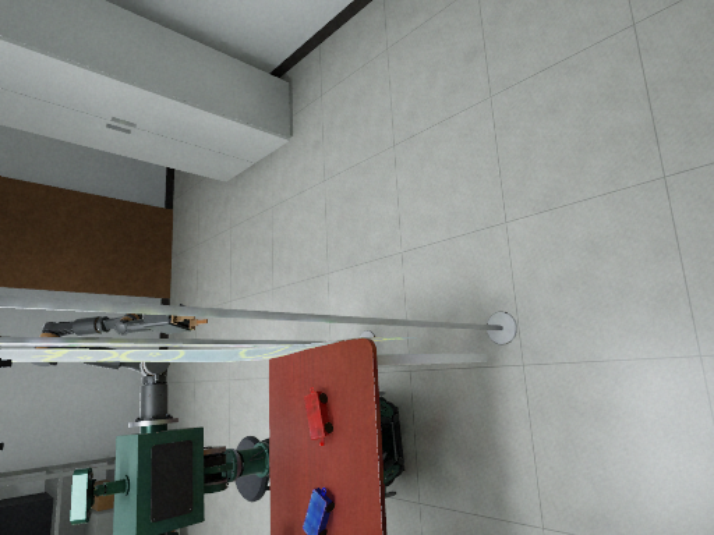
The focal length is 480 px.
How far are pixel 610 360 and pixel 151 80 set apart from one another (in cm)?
266.1

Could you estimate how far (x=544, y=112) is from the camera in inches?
78.23

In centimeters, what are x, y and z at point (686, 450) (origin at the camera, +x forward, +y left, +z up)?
(150.3, -103.0, -57.3)

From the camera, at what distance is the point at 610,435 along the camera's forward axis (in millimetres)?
1668

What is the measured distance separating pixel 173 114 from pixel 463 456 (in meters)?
2.496

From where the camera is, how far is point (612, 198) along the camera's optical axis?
1751 mm

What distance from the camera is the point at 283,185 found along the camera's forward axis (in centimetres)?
338.4

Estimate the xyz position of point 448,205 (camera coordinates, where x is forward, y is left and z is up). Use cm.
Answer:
(229.8, -43.6, 29.6)

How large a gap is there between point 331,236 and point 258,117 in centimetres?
96.2

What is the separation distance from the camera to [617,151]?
5.770 ft

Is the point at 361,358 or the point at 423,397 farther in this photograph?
the point at 423,397

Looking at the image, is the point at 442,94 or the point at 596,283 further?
the point at 442,94

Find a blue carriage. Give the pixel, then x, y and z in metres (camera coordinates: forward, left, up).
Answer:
(314, 527), at (1.565, 0.138, -0.846)

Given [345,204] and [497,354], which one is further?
[345,204]

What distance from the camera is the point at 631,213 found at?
170.0cm

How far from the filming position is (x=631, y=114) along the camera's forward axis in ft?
5.700

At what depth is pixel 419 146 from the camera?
2.480 metres

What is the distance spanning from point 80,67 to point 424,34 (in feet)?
5.844

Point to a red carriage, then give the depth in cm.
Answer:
[320, 410], 161.0 cm
